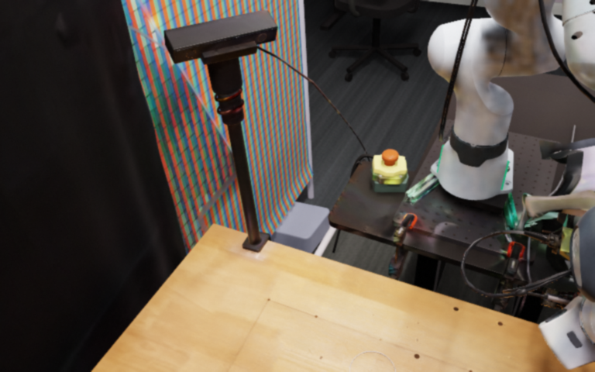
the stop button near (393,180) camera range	4 feet
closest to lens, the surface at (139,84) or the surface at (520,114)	The surface at (139,84)
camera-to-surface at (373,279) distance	3 feet
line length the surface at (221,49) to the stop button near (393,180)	2 feet
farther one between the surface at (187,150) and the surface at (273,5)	The surface at (273,5)
